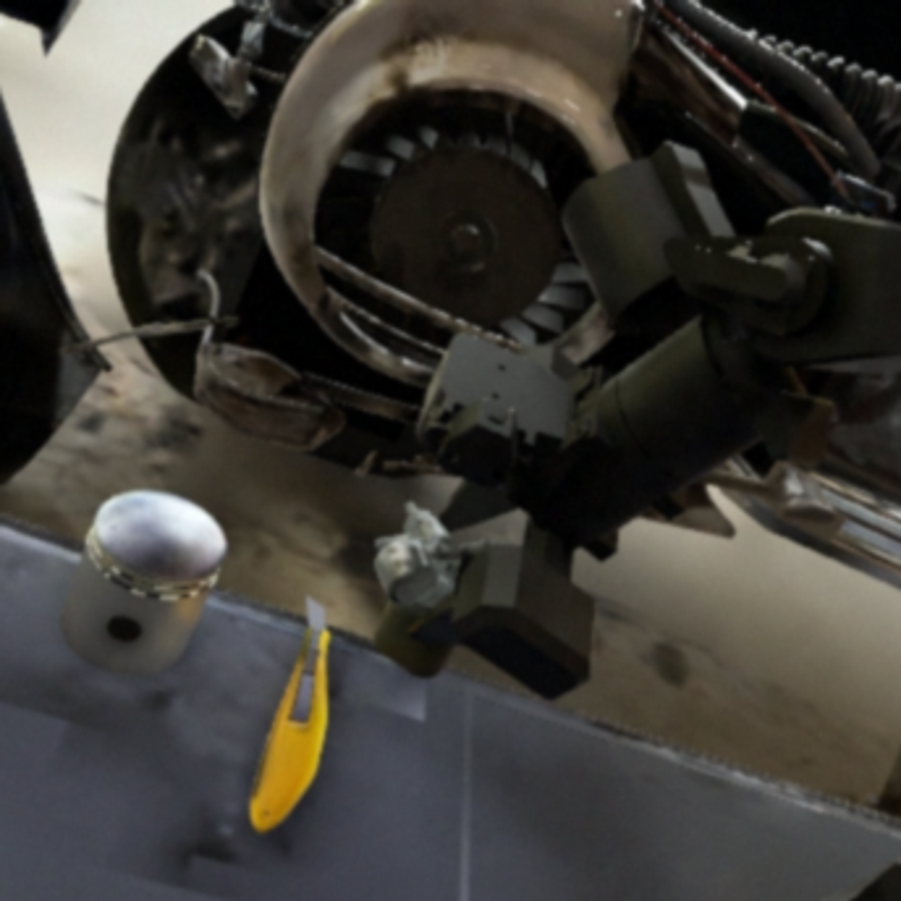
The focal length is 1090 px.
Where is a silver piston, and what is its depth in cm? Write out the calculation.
Pixel: (150, 559)
Edges: (106, 670), (177, 495)
Size in pixels = √((177 − 106)² + (670 − 495)²) = 189 px
Physical size ≈ 8.4 cm
Distance from the camera = focal length × physical size / size in pixels = 1090 × 8.4 / 189 = 48.4 cm
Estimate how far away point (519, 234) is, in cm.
66.6
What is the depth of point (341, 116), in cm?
61.2
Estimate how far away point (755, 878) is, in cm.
59.0
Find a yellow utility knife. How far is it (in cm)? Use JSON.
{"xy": [289, 732], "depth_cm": 49.5}
